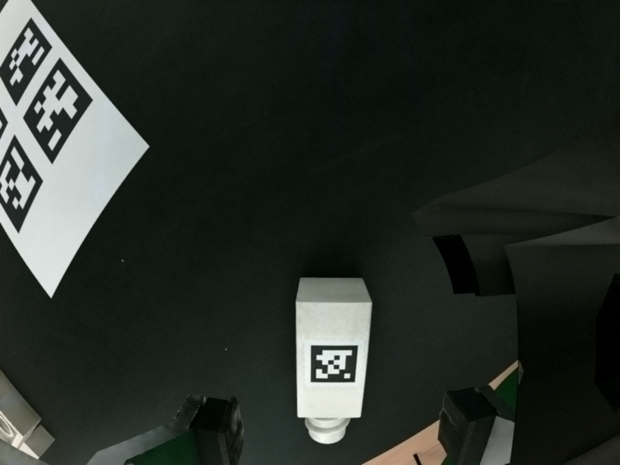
Q1. Estimate the camera's range to the white table leg at (327, 385). In meters, please. Return JSON.
A1. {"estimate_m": 0.130}

Q2. Which is farther out, the point at (447, 183) or the point at (477, 238)? Return JSON.
A2. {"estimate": "point at (447, 183)"}

Q3. Which has the lower depth value, the point at (402, 395) or the point at (575, 168)? Return JSON.
A3. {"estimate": "point at (575, 168)"}

Q4. how far the white table leg at (327, 385) from the point at (477, 238)
In meters, please. Return JSON.
A4. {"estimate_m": 0.132}

Q5. How far from the camera would you say the point at (378, 403) is? In meters, please. Return JSON.
A5. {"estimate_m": 0.166}

Q6. At what distance from the camera does the point at (243, 294) appear? In meters, please. Return JSON.
A6. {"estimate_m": 0.155}

Q7. Is it more than 0.072 meters from the camera to the point at (335, 253)? Return JSON.
A7. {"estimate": true}

